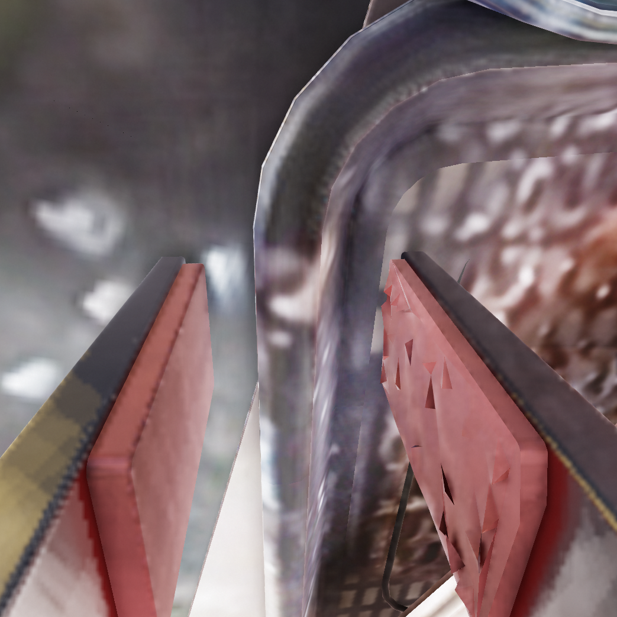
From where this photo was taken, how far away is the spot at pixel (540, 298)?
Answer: about 10.3cm
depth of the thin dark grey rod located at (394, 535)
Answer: about 14.4cm
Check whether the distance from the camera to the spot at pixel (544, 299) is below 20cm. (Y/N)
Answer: Y
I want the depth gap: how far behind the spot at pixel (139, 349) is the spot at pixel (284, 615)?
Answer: about 6.8cm
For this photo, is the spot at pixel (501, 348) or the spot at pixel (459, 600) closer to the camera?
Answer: the spot at pixel (501, 348)
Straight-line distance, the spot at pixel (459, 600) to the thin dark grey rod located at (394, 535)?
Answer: about 4.0cm
